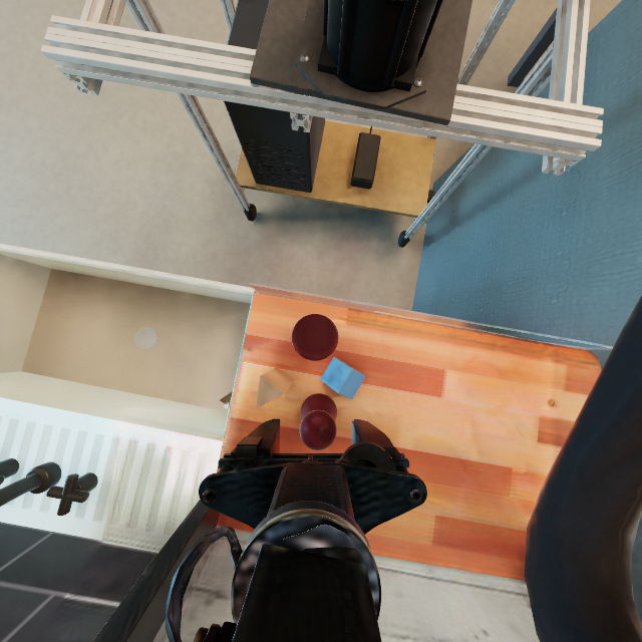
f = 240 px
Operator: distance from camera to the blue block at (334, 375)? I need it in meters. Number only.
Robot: 0.254
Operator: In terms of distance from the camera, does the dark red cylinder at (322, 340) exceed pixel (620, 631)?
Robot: Yes
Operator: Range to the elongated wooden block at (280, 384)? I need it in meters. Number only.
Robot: 0.206
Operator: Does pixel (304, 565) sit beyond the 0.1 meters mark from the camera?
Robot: No
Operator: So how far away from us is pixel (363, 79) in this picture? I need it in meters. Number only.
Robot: 0.213
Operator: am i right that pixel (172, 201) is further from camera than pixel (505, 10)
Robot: Yes
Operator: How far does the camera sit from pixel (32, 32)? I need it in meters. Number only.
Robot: 0.905
